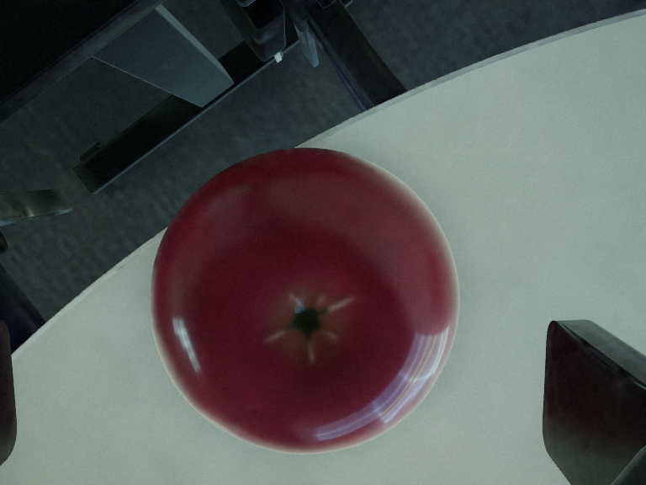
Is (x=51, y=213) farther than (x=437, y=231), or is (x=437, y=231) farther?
(x=51, y=213)

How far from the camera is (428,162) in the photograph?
20.8 centimetres

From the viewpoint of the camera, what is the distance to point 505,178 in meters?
0.209

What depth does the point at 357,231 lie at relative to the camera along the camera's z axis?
0.455 ft

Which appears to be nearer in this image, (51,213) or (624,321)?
(624,321)

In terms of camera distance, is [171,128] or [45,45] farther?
[171,128]

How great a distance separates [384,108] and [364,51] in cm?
11.5

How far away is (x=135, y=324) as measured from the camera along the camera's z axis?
215mm

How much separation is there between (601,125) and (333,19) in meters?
0.153

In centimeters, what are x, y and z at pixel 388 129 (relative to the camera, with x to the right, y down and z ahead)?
(2.0, -3.5, 20.7)

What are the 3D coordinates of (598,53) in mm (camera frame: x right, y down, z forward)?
(84, -58, 204)

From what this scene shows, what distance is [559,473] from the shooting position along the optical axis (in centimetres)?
22.1

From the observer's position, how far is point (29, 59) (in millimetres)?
270

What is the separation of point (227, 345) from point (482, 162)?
10.8 cm

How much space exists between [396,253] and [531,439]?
0.114 m

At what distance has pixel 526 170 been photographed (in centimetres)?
20.8

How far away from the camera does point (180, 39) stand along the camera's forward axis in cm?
69.8

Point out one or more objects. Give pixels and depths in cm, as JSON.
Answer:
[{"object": "red apple", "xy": [335, 262], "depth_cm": 13.8}]
